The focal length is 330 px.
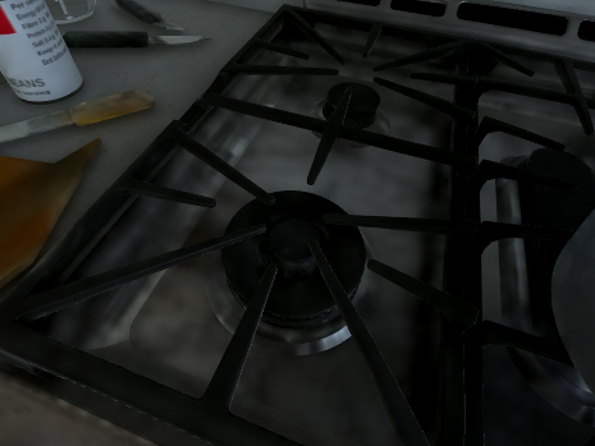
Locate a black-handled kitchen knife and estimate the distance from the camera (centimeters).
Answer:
(91, 36), 44.6 centimeters

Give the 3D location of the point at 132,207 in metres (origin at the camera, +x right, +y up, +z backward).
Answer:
(-0.144, 0.014, -0.282)

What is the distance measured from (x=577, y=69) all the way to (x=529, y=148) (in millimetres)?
133

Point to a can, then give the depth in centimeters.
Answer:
[1, 24], 30.7 centimeters

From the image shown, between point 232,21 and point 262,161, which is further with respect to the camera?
point 232,21

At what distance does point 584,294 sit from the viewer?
16.3cm

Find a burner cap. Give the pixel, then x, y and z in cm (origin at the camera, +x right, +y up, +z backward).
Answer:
(283, 234), at (-1.2, -0.9, -26.4)

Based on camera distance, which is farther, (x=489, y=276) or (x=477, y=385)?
(x=489, y=276)

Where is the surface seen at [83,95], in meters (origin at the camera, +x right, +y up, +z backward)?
(-0.264, 0.158, -0.392)

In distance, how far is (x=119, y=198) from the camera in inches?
9.84

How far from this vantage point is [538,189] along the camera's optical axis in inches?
13.03

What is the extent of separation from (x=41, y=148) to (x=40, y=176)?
0.056 metres

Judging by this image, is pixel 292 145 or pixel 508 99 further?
pixel 508 99

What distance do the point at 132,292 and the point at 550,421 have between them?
0.325 m

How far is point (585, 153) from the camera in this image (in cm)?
41.6

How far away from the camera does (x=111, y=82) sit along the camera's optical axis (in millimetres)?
412

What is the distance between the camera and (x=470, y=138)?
349 millimetres

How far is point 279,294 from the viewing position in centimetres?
24.4

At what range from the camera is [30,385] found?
178mm

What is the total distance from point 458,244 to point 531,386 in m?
0.114
